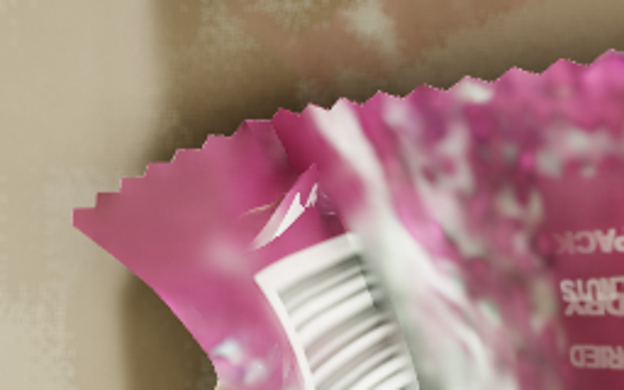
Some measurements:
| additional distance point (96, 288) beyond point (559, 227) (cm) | 3.0 |
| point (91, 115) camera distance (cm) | 12.5 |
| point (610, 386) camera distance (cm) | 10.0 |
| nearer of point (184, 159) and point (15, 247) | point (184, 159) |
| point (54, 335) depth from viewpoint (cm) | 13.3 |
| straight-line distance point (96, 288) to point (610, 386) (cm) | 4.9 |
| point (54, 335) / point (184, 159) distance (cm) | 3.1 |
